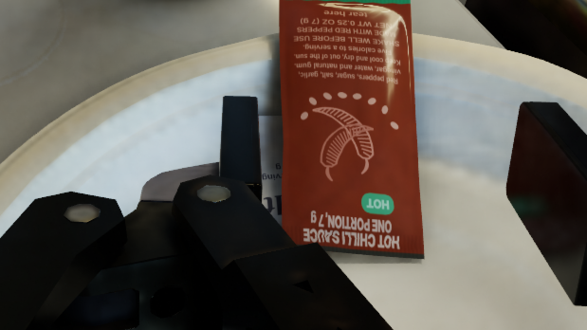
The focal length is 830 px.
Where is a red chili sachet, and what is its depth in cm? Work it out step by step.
Position in the image: (361, 78)
Opposite edges: (282, 121), (416, 119)
Size in the image = sqrt((416 - 282)^2 + (121 - 119)^2) = 134 px
Real size: about 3.6 cm
Distance from the camera = focal length * real size / size in the image = 830 * 3.6 / 134 = 22.3 cm
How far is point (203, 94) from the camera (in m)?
0.23
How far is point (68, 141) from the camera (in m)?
0.21
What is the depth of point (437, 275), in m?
0.21
